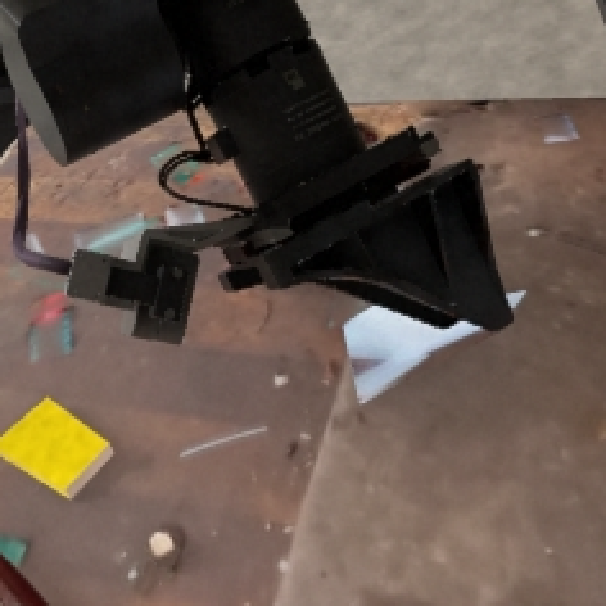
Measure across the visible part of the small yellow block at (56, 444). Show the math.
Real size ≈ 3.6 cm
Edges: (33, 476), (76, 419)
Size in the image = √((76 − 33)² + (476 − 419)²) = 71 px
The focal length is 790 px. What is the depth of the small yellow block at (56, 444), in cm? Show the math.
Distance = focal length × real size ÷ size in the image = 790 × 3.6 ÷ 71 = 40.1 cm
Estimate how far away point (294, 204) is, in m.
0.32
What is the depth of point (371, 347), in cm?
40.3
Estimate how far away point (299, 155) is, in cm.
33.3
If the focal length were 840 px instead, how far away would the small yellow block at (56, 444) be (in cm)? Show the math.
Distance = focal length × real size ÷ size in the image = 840 × 3.6 ÷ 71 = 42.6 cm
